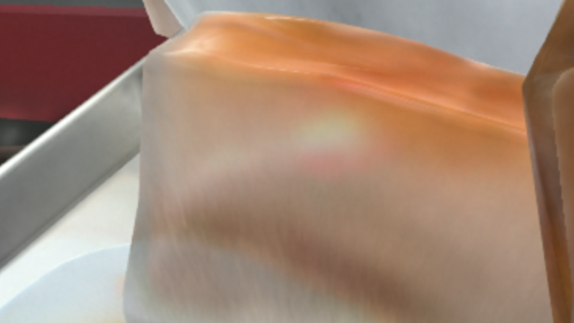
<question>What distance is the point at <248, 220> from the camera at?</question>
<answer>Around 58.0 centimetres.</answer>
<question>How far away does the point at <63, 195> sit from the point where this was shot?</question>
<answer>Around 76.0 centimetres.</answer>
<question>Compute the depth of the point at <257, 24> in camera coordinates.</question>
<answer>Around 60.5 centimetres.</answer>
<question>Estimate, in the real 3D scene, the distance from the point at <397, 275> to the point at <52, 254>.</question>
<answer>Around 17.0 centimetres.</answer>
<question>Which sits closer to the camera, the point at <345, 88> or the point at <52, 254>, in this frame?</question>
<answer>The point at <345, 88>.</answer>
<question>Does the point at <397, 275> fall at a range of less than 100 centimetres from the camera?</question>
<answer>Yep.</answer>
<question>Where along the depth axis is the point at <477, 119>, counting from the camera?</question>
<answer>Around 56.6 centimetres.</answer>
